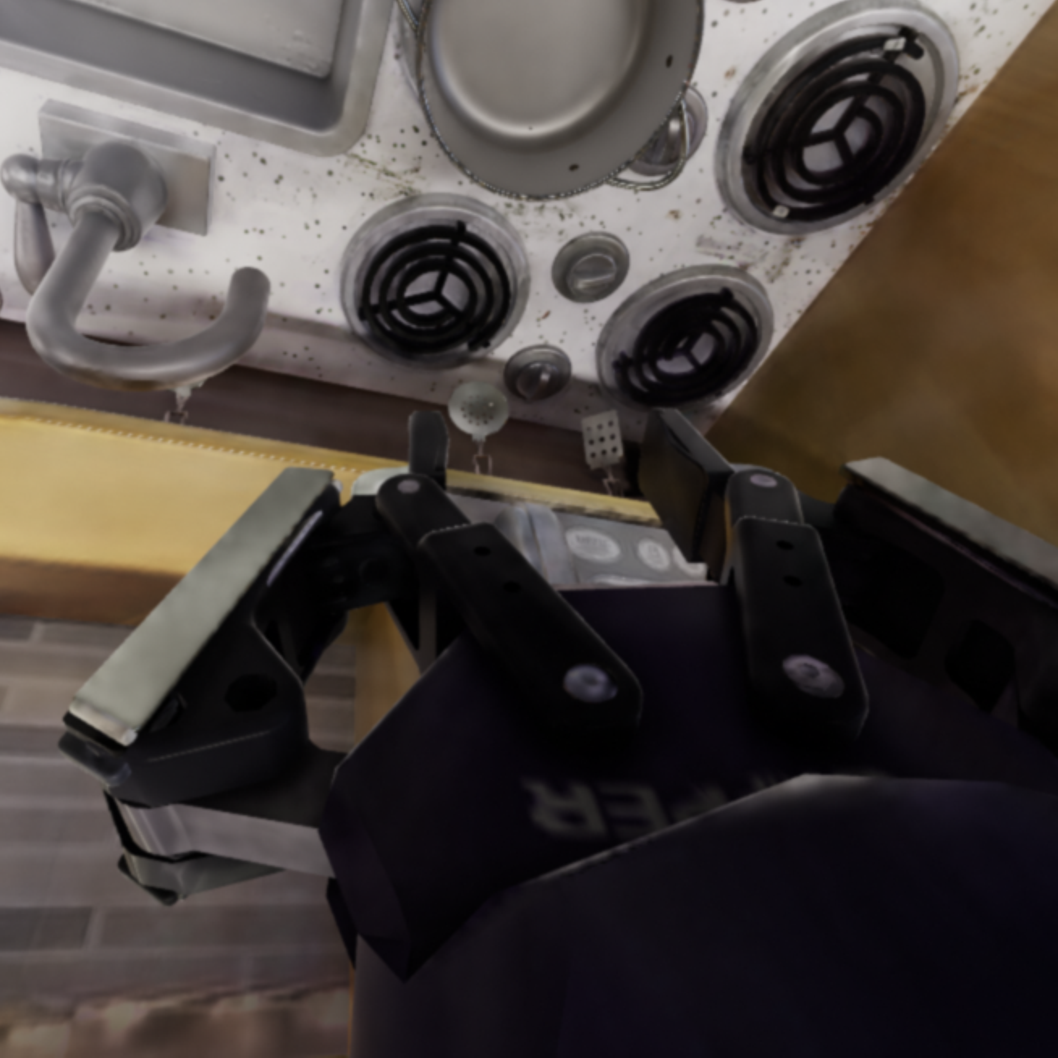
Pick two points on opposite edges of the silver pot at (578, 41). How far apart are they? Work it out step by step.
Real span ≈ 13.1 cm
Edges: (416, 47), (700, 47)
Span in the image = 700 - 416 = 284 px
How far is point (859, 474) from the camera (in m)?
0.118
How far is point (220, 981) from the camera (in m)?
0.243
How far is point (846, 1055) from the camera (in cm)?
3.1
